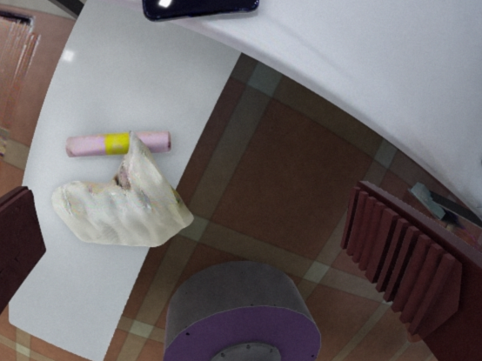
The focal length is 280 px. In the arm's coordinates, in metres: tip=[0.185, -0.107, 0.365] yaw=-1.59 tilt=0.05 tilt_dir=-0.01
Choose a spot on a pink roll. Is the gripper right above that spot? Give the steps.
Pink roll: at (84, 143)
Where the gripper would land: (191, 126)
Offset right in the image ≈ -0.151 m
Offset up in the image ≈ -0.014 m
Image right, in the arm's axes = (cos(yaw), sin(yaw)) = (cos(-1.59), sin(-1.59)) = (-0.019, -1.000)
Image up, in the arm's axes = (-sin(yaw), cos(yaw)) = (1.000, -0.019)
Move = offset right * image right + offset up * image up = -0.151 * (-0.019, -1.000) + (-0.014) * (1.000, -0.019) = (-0.011, 0.151) m
New position = tip + move = (0.185, -0.107) + (-0.011, 0.151) = (0.174, 0.044) m
Distance to move = sqrt((-0.011)^2 + 0.151^2) = 0.151 m
Lined up (within 0.02 m)? 0.151 >= 0.02, so no
